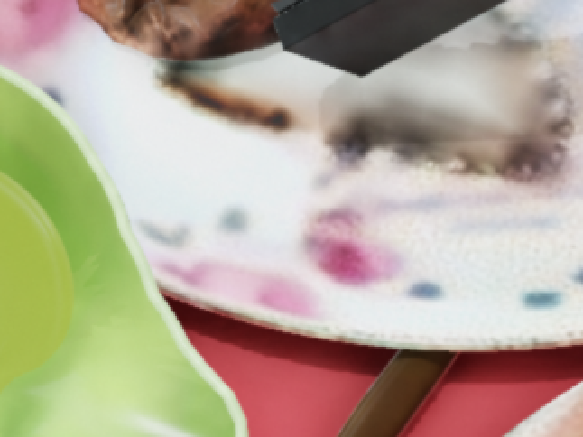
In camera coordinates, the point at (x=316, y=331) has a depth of 770 millimetres.
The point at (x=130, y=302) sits 742 millimetres from the camera.
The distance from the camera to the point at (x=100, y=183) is 747 millimetres.
